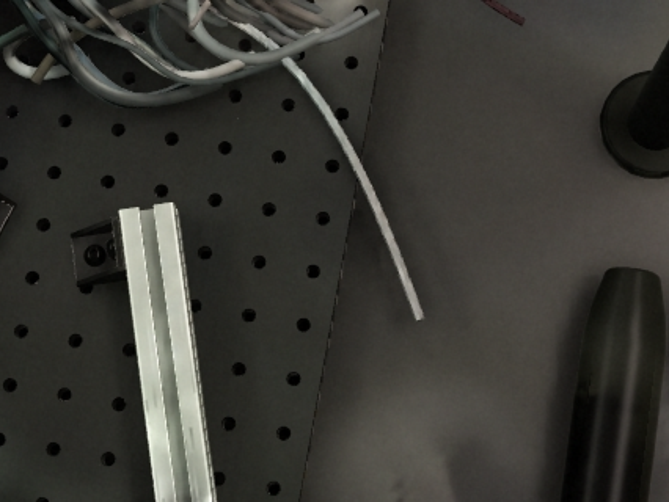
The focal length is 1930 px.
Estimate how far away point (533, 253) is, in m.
0.906
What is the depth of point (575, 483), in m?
0.854
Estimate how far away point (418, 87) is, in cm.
92.2
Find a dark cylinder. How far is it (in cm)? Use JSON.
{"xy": [614, 407], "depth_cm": 85.4}
